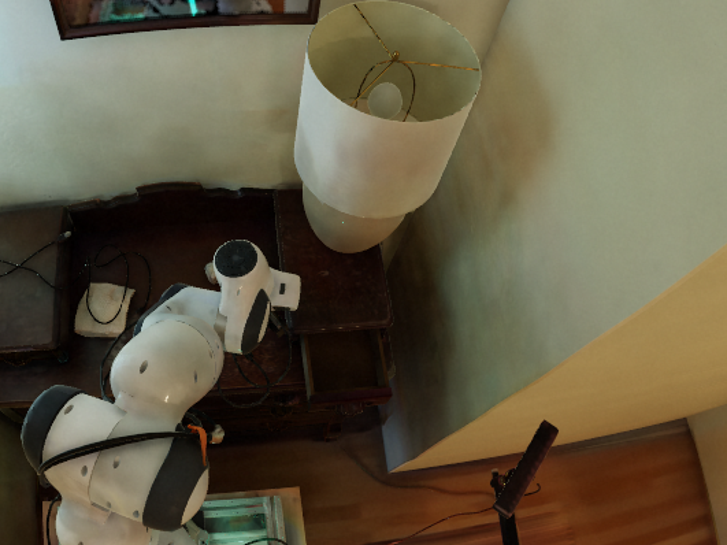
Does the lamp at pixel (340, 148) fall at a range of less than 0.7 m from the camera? no
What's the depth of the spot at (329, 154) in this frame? Roughly 0.952 m.
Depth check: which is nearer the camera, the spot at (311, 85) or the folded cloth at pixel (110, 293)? The closer one is the spot at (311, 85).
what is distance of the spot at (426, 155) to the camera Approximately 0.930 m.
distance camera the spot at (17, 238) Its depth is about 1.248 m.
